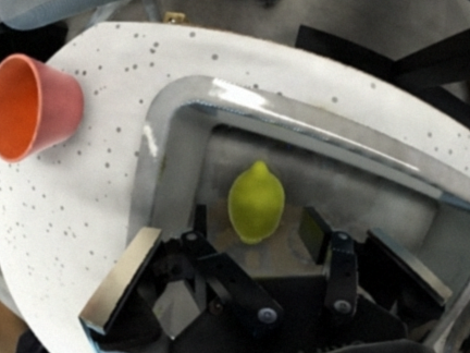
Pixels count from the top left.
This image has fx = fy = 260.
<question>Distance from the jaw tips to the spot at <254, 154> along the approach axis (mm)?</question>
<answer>34 millimetres</answer>
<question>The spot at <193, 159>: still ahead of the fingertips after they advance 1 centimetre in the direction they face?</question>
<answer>Yes</answer>
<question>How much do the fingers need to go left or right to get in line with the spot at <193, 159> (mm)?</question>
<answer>Left: 41 millimetres</answer>
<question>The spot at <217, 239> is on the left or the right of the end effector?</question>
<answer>Left</answer>
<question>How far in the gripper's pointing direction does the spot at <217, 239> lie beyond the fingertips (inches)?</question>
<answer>1.2 inches</answer>
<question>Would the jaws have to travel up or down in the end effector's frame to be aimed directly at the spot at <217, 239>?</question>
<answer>Down</answer>
